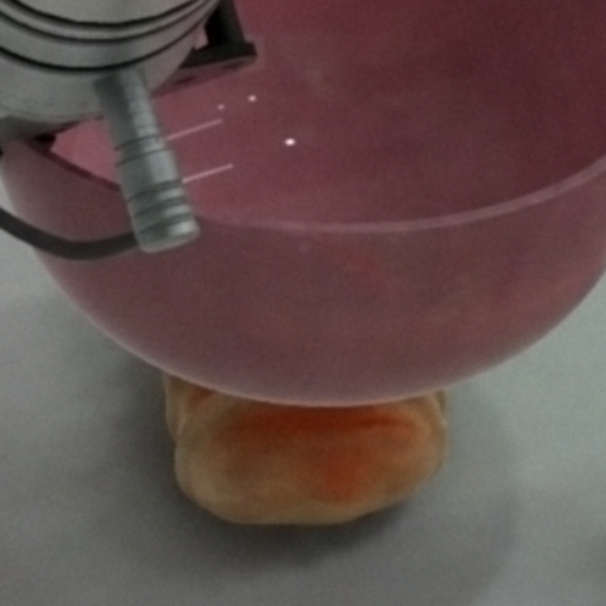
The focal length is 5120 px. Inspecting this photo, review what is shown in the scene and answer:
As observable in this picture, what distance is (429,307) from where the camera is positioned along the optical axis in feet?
3.34

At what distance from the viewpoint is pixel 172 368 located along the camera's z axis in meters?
1.05

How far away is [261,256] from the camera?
1007 millimetres

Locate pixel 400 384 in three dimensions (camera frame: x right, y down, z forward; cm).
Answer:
(2.0, 1.7, 104.0)

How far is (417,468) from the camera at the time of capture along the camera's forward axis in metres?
1.16

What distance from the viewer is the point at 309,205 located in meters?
1.12

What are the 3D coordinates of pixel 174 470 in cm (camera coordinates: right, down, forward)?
(-3.0, 3.9, 119.1)

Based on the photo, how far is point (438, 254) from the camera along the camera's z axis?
3.309 feet

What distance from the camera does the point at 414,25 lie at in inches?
44.50

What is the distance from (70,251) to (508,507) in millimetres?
274

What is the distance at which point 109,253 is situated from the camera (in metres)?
0.93

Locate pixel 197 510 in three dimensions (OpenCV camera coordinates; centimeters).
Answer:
(-2.4, 4.8, 117.8)

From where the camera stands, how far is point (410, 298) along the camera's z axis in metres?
1.02
